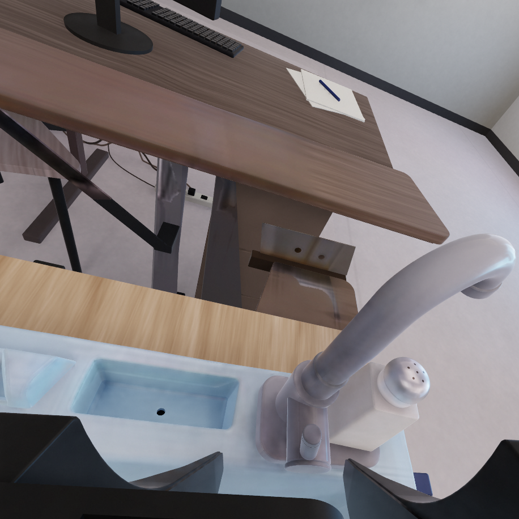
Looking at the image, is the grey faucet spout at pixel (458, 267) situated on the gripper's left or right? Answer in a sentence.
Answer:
To line up with the grey faucet spout at pixel (458, 267), the gripper must shift right.
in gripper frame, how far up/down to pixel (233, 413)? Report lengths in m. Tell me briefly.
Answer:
Move 0.03 metres down.
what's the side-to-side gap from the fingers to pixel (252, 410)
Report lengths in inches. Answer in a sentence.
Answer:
The horizontal offset in the image from the tool tip to pixel (252, 410) is 1 inch to the left.
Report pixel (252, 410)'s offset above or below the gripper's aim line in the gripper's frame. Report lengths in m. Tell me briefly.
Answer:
It's 0.03 metres down in the gripper's frame.
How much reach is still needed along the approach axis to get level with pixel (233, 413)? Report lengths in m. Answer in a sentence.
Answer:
Ignoring sideways offset, pixel (233, 413) is ahead of the fingertips along the gripper's pointing direction by 0.06 metres.
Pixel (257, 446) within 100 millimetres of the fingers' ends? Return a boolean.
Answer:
true
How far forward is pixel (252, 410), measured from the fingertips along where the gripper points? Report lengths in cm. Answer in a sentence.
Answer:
Moving straight along its axis, the tool tip reaches the level of pixel (252, 410) after 6 centimetres.
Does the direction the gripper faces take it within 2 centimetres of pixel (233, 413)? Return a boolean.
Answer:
false
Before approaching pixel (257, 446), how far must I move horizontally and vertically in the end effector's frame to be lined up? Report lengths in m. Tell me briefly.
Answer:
Go 0.02 metres to the left and 0.04 metres down.
